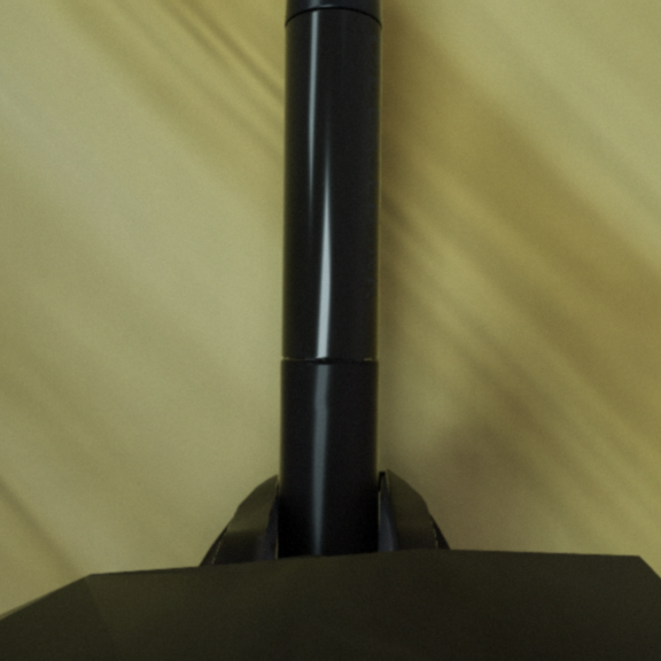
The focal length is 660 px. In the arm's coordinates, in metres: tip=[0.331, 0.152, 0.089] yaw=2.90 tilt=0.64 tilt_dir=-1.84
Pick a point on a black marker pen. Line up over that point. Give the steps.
Black marker pen: at (331, 92)
Spot straight below the gripper: (328, 463)
Offset right in the image ≈ 0.000 m
Offset up in the image ≈ 0.068 m
Image right, in the arm's axes = (cos(yaw), sin(yaw)) = (cos(2.90), sin(2.90)) = (-0.971, 0.239)
Image up, in the arm's axes = (-sin(yaw), cos(yaw)) = (-0.239, -0.971)
Move = offset right × image right + offset up × image up = 0.000 × (-0.971, 0.239) + 0.068 × (-0.239, -0.971) = (-0.016, -0.066) m
Target = tip + move = (0.331, 0.152) + (-0.016, -0.066) = (0.315, 0.086) m
Length of the move = √((-0.016)² + (-0.066)²) = 0.068 m
Already lined up (within 0.02 m)? 0.068 ≥ 0.02, so no
